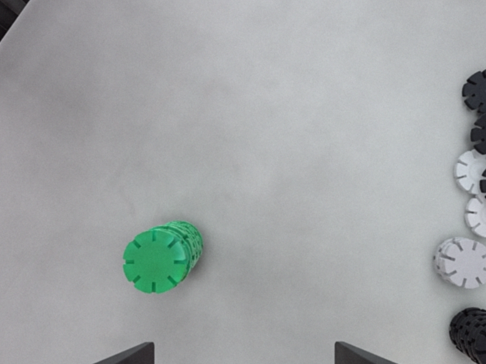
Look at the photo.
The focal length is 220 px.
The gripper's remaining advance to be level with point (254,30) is 3.4 inches.
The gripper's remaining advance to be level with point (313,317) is 3.3 inches.
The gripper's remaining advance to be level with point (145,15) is 3.5 inches.
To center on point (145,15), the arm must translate left.
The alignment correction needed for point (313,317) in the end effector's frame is 1.9 inches right and 1.2 inches down.
